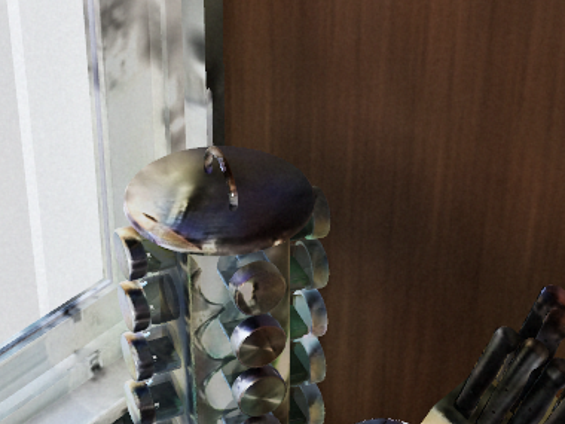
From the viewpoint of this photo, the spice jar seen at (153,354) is 1.41 metres away.
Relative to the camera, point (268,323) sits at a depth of 1.33 metres.
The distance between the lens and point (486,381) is 1.27 metres.
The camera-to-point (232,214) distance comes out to 1.33 metres.
